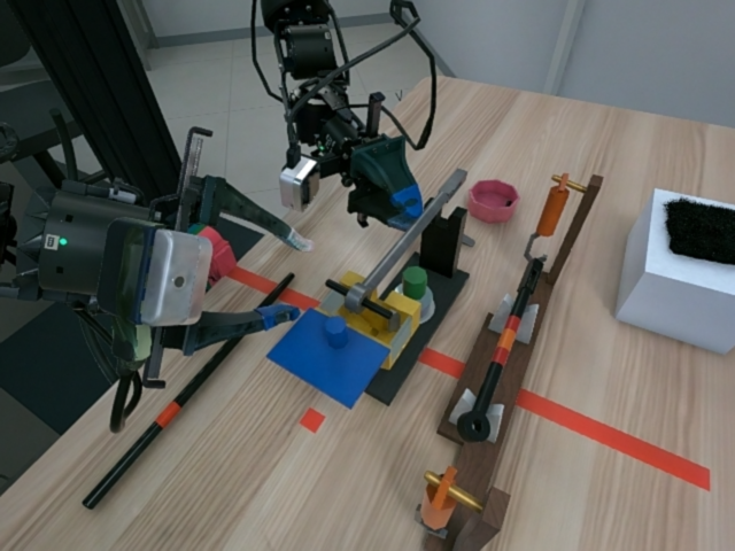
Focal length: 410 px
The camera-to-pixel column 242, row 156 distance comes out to 201.9 cm.
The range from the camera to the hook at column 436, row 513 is 23.7 cm.
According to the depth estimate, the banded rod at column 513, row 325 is 38.5 cm from the camera.
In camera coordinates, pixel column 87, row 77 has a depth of 36.2 cm.
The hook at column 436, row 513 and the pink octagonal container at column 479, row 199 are 46.3 cm apart.
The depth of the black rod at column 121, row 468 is 36.4 cm.
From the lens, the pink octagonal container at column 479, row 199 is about 60.7 cm away.
